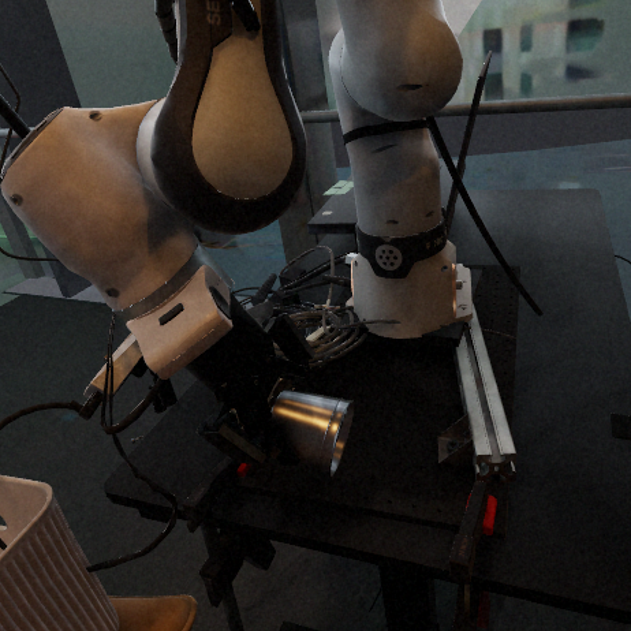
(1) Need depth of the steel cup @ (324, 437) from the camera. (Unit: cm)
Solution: 49.1
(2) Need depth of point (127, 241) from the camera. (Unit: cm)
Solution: 37.7
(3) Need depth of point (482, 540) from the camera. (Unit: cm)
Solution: 49.1
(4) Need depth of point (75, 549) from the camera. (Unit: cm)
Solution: 42.7
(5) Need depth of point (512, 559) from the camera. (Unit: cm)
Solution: 47.0
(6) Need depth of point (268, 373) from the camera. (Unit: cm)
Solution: 49.8
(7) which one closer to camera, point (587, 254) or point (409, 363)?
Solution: point (409, 363)
